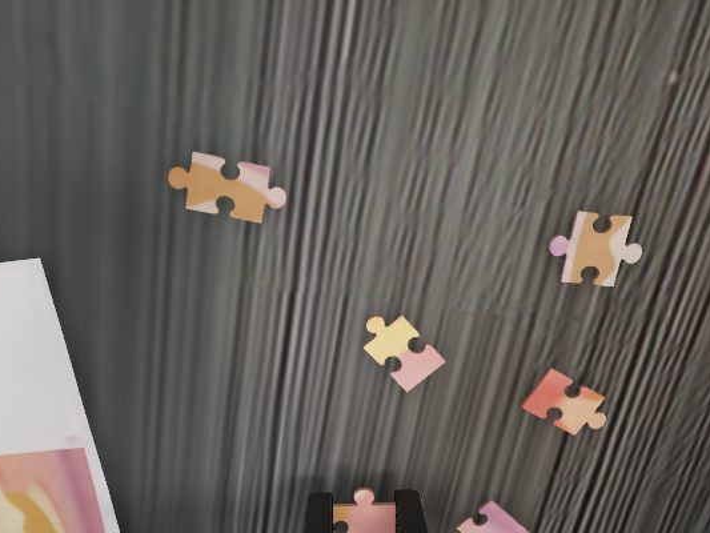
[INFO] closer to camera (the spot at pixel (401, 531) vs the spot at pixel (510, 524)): the spot at pixel (401, 531)
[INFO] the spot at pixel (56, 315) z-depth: 15.6 cm
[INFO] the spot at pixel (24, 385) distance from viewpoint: 16.2 cm
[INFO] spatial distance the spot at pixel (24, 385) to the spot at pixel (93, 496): 4.3 cm
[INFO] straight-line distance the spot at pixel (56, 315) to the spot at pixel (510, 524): 15.9 cm
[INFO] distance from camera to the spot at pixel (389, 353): 16.3 cm
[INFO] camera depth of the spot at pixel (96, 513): 17.6 cm
